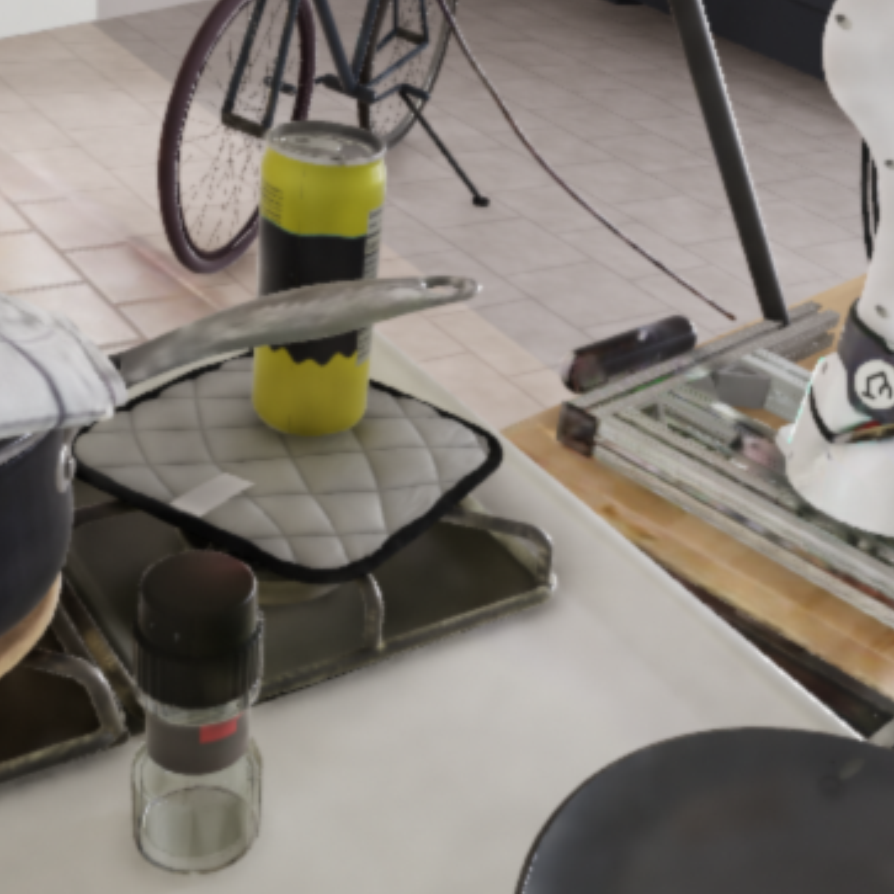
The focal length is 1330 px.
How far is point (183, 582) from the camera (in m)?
0.440
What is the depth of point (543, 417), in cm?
117.7
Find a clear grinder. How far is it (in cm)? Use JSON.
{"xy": [198, 799], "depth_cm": 46.8}
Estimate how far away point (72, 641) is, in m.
0.572
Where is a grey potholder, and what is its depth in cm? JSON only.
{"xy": [178, 434], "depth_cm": 65.0}
